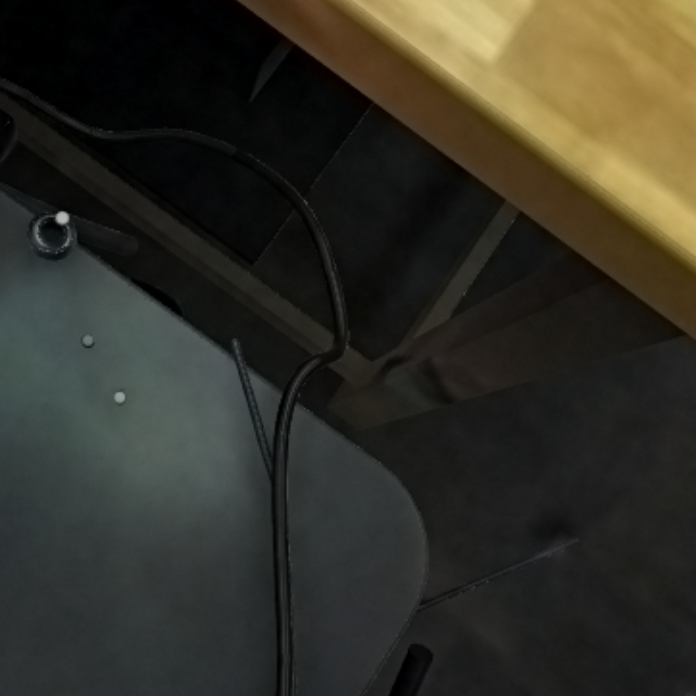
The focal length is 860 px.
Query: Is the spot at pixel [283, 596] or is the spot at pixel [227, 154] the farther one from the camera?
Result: The spot at pixel [227, 154]
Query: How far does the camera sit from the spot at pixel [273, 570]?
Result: Around 17.3 cm
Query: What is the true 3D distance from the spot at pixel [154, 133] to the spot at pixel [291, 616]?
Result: Around 13.1 cm
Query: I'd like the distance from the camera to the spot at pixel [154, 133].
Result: Around 22.8 cm
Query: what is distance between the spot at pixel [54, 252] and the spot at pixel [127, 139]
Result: Around 7.0 cm
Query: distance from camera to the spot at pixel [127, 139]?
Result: Around 23.0 cm
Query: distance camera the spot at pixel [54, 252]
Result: Around 17.1 cm
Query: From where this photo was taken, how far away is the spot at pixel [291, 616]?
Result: Around 17.2 cm
